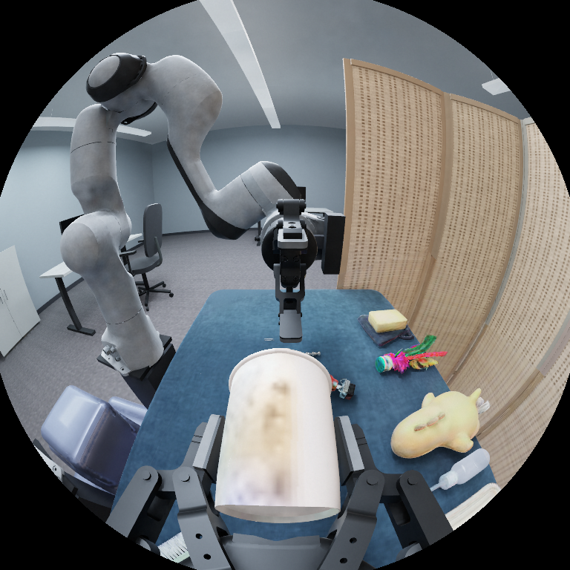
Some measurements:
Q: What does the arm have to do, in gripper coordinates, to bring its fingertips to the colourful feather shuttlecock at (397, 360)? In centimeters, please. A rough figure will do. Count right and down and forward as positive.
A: [+28, +19, +29]
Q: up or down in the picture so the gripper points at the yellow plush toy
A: down
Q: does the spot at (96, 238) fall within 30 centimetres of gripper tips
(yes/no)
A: no
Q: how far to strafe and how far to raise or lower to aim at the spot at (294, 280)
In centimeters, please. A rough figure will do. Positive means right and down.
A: [+1, -5]
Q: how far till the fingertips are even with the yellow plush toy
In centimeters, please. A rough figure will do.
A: 7
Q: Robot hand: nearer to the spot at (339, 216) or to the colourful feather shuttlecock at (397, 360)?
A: spot at (339, 216)
